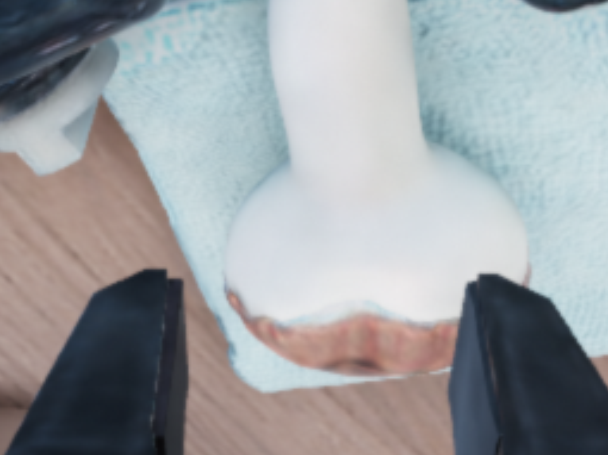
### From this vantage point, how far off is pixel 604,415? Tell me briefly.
Roughly 11.9cm.

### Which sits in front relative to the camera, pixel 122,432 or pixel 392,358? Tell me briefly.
Pixel 122,432 is closer.

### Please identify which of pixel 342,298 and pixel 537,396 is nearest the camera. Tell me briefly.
Pixel 537,396 is closest.

